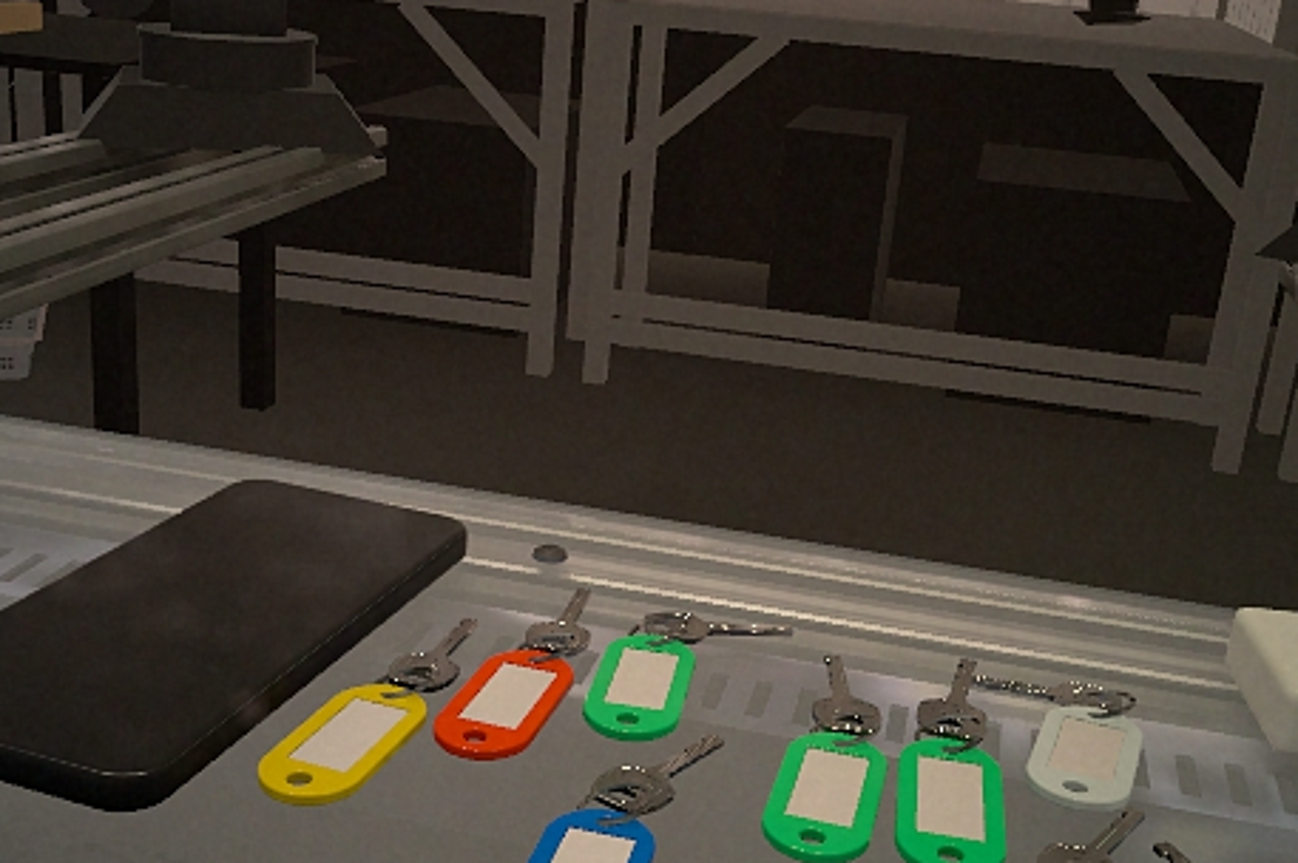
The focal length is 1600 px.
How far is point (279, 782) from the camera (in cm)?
31.8
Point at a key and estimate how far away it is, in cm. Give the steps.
Position in the image: (950, 790)
Edge pixels: (897, 770), (1002, 770)
Span in pixels = 1002 - 897 = 105 px
Physical span ≈ 2.3 cm
Depth = focal length · physical span / span in pixels = 1600 · 2.3 / 105 = 35.0 cm
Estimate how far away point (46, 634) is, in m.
0.357
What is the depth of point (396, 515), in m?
0.439
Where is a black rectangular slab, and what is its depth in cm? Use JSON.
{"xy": [240, 569], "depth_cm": 39.8}
